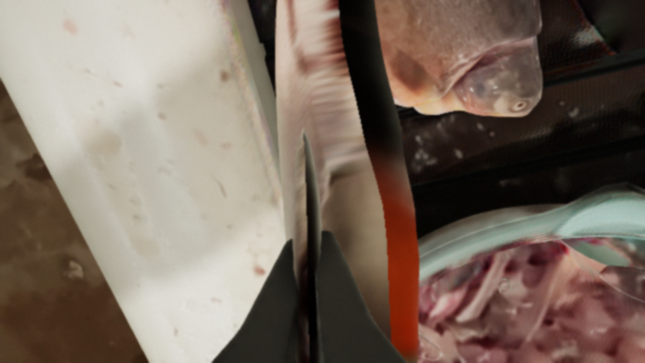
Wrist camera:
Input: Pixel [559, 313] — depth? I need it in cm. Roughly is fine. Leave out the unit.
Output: 58
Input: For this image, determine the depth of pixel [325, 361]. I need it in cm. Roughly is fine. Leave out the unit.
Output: 8
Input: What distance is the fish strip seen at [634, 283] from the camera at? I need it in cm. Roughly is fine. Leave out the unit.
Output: 60
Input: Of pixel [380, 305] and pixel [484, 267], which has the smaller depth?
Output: pixel [380, 305]
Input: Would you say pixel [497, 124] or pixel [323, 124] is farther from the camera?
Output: pixel [497, 124]
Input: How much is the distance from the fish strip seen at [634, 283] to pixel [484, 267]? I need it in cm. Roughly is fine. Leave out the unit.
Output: 14
